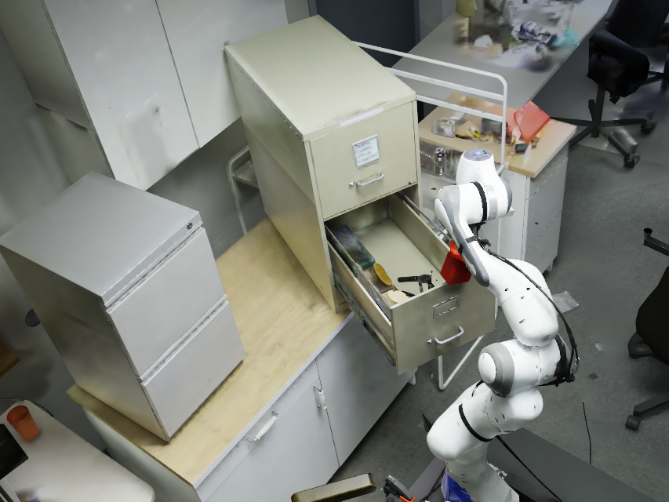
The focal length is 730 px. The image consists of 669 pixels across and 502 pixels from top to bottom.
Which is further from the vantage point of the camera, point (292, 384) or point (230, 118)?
point (230, 118)

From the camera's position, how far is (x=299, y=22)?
2.681 metres

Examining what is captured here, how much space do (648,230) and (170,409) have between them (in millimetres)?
1470

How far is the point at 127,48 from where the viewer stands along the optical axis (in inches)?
90.60

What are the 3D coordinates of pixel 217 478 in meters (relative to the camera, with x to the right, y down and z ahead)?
(-0.376, 0.734, 2.334)

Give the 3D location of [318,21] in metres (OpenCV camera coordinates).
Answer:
(-0.061, -0.840, 2.665)

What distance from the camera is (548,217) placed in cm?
350.8

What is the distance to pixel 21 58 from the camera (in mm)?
2296

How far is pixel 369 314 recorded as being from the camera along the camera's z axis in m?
2.335

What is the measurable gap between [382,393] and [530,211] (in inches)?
41.22

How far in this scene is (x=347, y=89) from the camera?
2275 millimetres

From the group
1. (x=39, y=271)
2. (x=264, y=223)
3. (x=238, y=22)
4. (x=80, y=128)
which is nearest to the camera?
(x=39, y=271)

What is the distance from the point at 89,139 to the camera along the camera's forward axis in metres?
2.363

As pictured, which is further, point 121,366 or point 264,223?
point 264,223

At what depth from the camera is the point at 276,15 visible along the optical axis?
9.315 feet

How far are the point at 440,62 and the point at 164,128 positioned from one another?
1.144 meters

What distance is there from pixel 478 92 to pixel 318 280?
99.8 centimetres
